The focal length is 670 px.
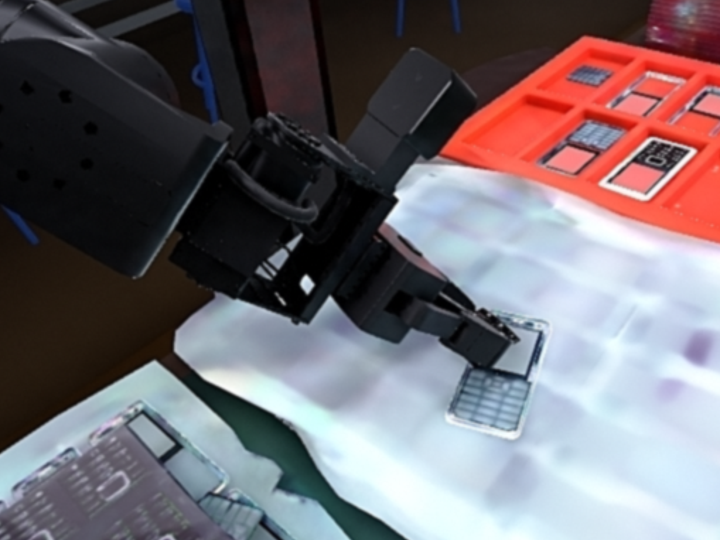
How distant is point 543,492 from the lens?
1.450 ft

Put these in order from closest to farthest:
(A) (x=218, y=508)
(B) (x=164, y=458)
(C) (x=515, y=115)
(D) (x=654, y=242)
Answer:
(A) (x=218, y=508) < (B) (x=164, y=458) < (D) (x=654, y=242) < (C) (x=515, y=115)

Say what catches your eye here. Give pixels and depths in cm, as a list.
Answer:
- white foam liner (691, 458): 44.8 cm
- phone housing (634, 180): 73.3 cm

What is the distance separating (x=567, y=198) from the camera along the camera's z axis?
0.698 m

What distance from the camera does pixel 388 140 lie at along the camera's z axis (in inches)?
14.97

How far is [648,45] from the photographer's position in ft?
3.272

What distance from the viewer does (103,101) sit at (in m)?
0.280

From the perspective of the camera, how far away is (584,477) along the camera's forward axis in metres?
0.447

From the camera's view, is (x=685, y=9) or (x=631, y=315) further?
(x=685, y=9)

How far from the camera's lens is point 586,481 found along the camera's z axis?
445mm

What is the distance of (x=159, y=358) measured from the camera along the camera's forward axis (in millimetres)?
1693

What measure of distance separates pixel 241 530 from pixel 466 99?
0.323 metres

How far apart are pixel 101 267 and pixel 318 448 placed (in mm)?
1701

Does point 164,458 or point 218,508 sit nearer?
point 218,508

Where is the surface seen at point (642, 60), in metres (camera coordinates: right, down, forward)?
(0.390, -0.288, 0.930)

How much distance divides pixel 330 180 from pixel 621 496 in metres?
0.763

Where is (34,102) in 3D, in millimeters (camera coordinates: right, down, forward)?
(-131, -67, 276)

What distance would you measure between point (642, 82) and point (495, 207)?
37.2cm
